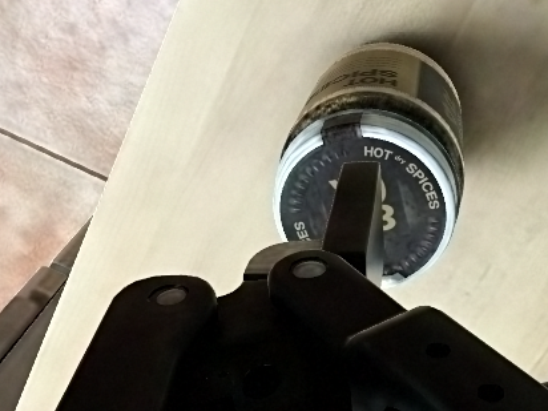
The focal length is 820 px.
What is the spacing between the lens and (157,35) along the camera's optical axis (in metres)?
1.29

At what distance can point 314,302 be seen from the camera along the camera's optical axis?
10.8 cm

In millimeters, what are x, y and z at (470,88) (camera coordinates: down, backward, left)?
(-43, -294, -72)

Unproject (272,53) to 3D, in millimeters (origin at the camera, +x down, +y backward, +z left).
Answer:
(-55, -304, 0)

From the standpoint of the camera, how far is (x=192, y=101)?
0.32 m

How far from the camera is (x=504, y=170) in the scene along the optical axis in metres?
0.30

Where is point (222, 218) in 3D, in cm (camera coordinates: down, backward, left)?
(0.5, -33.8, 2.0)

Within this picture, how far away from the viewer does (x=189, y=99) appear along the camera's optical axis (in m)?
0.32

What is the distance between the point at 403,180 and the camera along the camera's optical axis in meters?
0.22

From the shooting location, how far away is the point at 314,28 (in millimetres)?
297

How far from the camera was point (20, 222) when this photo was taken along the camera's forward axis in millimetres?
1487

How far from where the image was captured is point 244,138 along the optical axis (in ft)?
1.05
